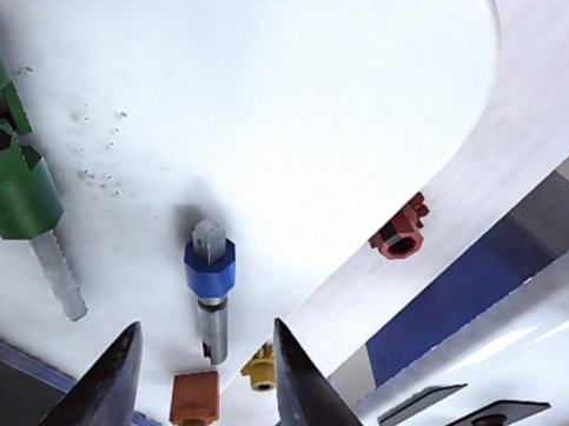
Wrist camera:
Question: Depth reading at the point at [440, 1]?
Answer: 3.6 in

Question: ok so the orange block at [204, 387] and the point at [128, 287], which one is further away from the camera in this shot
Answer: the orange block at [204, 387]

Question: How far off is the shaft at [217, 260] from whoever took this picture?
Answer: 5.1 in

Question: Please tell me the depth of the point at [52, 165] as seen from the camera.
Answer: 4.3 in

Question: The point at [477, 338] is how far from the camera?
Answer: 13.4 in

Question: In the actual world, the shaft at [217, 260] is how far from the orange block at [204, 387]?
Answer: 5.3 in

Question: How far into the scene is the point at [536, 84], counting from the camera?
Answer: 7.1 in

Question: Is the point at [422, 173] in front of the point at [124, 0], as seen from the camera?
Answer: no

